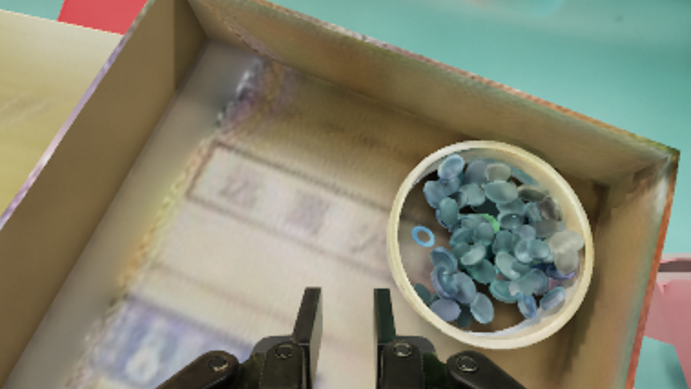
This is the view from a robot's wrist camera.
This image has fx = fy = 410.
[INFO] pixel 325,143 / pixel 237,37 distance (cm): 9.9
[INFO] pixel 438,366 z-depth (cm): 12.9
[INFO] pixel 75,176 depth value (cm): 24.4
